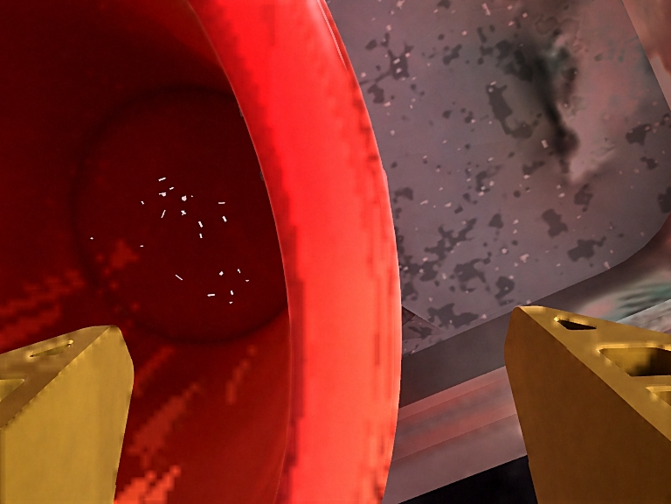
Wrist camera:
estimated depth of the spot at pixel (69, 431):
7 cm.
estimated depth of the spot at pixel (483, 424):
22 cm.
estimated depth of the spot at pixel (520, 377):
9 cm.
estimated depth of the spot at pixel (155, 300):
42 cm.
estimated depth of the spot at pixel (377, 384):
10 cm.
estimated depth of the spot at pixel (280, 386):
23 cm.
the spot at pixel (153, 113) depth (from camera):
39 cm.
